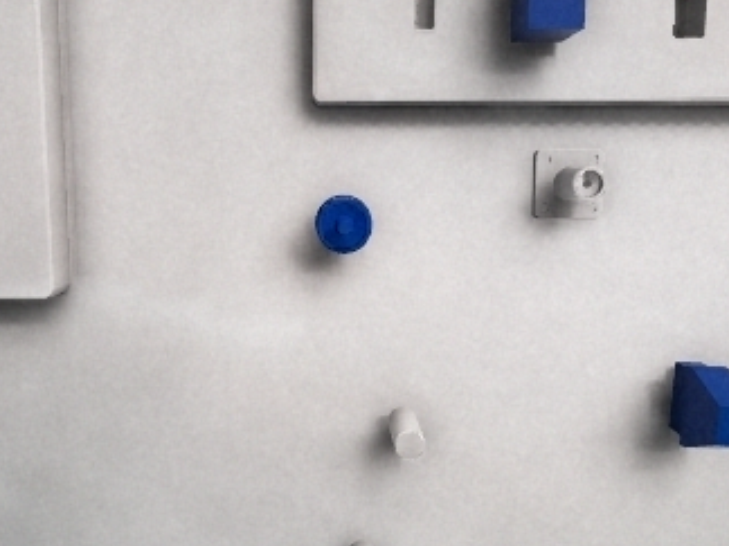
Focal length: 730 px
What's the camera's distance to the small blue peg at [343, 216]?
Approx. 17.7 centimetres.
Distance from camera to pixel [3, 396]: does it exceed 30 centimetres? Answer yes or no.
No.
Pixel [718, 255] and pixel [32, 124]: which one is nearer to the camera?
Pixel [32, 124].
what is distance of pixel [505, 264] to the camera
Approx. 19.4 centimetres.
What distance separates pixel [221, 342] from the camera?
Approx. 19.3 centimetres.
